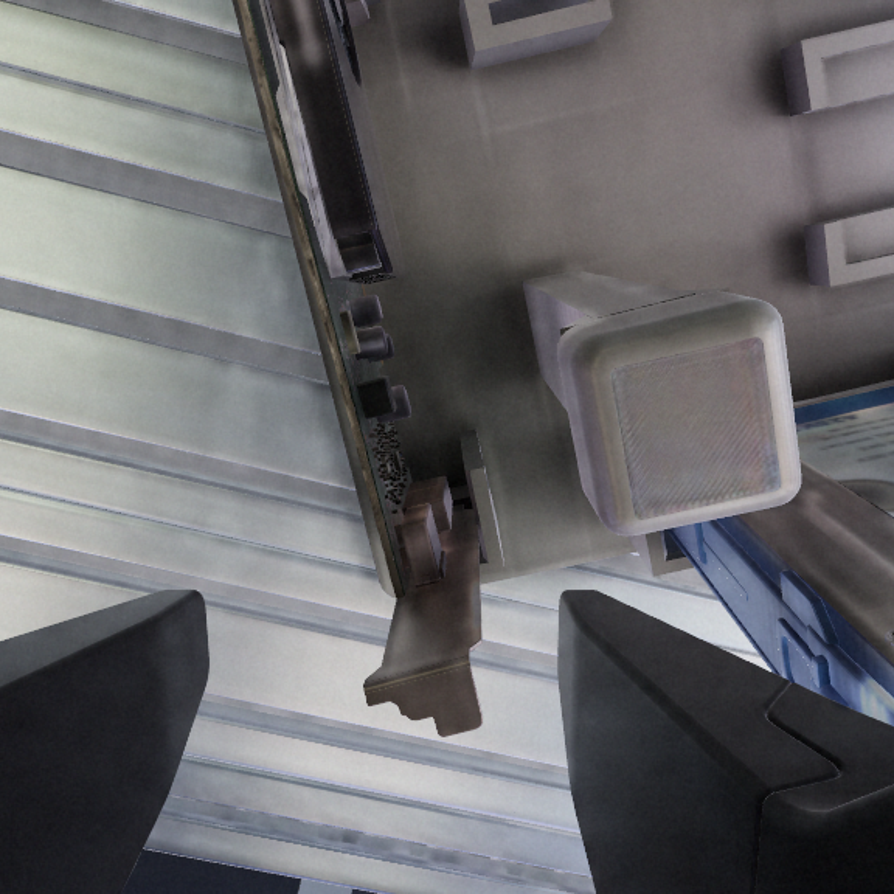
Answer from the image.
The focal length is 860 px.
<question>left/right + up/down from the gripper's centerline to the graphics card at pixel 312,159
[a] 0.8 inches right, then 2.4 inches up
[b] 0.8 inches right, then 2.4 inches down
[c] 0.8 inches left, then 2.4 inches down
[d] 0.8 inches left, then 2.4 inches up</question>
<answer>[d]</answer>
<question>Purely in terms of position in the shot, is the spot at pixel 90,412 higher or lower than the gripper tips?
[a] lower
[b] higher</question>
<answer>[b]</answer>
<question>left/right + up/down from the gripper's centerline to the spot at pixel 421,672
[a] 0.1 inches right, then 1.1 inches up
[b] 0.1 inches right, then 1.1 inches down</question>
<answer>[b]</answer>
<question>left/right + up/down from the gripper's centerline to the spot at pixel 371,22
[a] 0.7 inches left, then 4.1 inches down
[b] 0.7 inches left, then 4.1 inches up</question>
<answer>[b]</answer>
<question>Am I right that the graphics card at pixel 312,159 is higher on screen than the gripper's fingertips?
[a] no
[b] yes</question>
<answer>[b]</answer>
